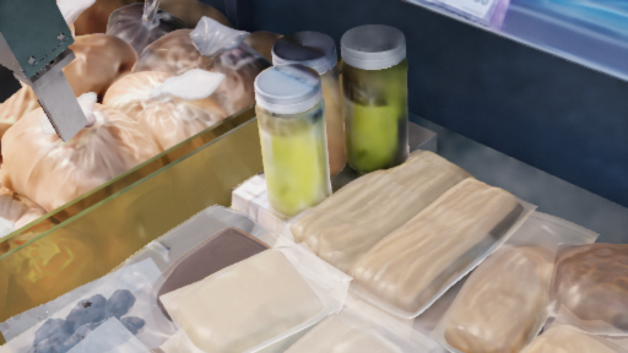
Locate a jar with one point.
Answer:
(366, 107)

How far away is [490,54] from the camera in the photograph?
969 millimetres

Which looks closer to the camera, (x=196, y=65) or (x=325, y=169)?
(x=325, y=169)

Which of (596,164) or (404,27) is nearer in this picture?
(596,164)

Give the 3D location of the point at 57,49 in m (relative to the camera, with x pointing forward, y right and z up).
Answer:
(0.659, -0.176, 0.087)

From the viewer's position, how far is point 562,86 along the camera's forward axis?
0.922m

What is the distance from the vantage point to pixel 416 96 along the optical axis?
1.075m

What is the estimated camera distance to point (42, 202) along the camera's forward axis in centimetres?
95.3

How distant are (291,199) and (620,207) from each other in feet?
1.050

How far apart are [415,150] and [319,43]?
0.167 metres

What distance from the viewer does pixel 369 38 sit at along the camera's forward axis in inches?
35.52

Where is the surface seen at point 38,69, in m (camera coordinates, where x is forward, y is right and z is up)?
(0.654, -0.187, 0.073)

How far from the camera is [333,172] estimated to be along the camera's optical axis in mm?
949

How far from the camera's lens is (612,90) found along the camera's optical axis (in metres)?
0.882

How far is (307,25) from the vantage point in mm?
1157

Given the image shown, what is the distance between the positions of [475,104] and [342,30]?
0.193 meters

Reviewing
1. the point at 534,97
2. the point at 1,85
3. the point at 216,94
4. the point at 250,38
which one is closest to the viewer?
the point at 1,85

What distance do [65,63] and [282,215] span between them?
0.300m

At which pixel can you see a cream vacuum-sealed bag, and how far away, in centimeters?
(239, 311), 75.5 centimeters
